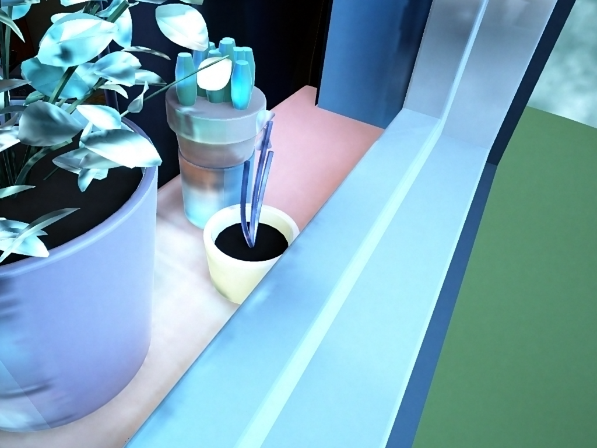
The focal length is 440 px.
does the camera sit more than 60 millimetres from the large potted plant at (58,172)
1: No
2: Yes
2
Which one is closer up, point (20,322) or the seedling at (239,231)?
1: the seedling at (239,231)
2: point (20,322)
2
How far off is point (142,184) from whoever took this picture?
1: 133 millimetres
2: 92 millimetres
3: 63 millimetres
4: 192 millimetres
1
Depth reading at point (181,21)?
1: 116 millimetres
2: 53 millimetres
1
